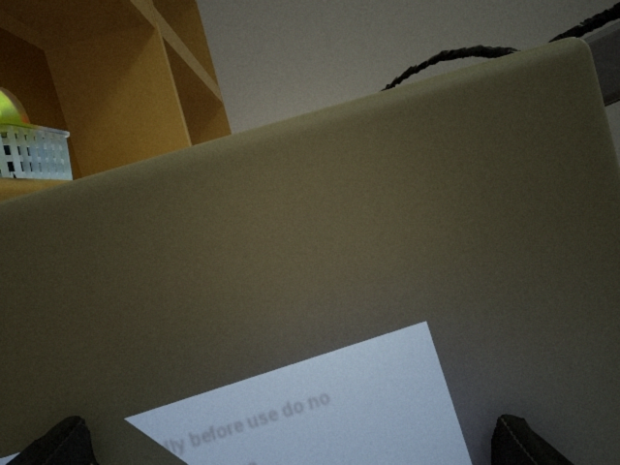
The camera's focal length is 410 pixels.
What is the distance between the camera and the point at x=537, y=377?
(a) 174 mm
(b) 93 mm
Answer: (b)
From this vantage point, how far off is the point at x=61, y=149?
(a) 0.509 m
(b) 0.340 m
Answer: (a)
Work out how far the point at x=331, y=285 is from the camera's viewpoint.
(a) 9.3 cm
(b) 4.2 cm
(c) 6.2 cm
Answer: (a)
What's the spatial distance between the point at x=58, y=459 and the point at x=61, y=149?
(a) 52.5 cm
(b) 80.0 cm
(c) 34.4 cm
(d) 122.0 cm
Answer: (a)
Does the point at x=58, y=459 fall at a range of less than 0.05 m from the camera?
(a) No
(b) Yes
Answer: (a)
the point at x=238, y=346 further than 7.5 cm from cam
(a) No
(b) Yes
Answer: (b)
